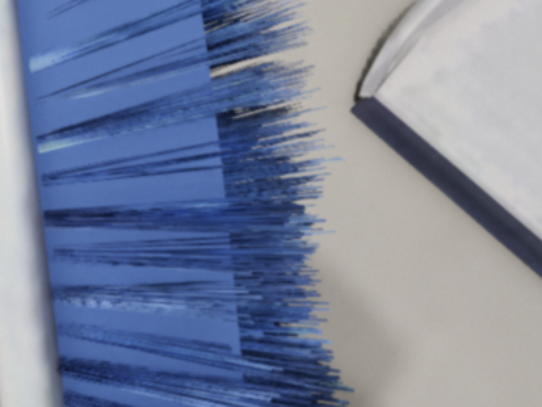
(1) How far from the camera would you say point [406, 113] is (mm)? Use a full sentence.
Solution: Relative to the camera, point [406, 113] sits at a depth of 246mm.
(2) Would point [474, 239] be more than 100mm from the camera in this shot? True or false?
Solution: True
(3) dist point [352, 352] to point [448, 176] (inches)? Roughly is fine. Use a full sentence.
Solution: As the crow flies, point [352, 352] to point [448, 176] is 4in.
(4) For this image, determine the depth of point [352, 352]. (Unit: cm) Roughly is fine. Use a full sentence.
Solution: The camera sees point [352, 352] at a depth of 26cm.
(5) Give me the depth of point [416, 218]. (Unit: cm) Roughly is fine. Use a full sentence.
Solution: Along the camera's viewing axis, point [416, 218] is 27cm out.
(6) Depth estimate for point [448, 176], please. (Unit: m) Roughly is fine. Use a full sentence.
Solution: Point [448, 176] is at a depth of 0.26m.
